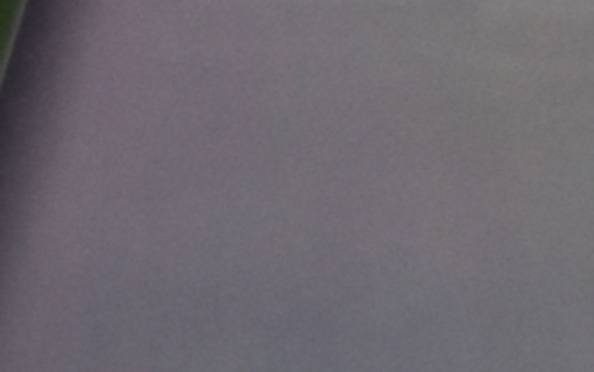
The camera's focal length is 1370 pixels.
> What's the range from the camera to the spot at pixel (264,195)? A rough figure will do.
19 centimeters
> the depth at the spot at pixel (136,161)? A rough figure will do.
19 centimeters
> Need to know the nearer one: the spot at pixel (15,21) or the spot at pixel (454,245).
The spot at pixel (15,21)
> Estimate the camera's range to the spot at pixel (76,51). A rough figure will do.
19 centimeters
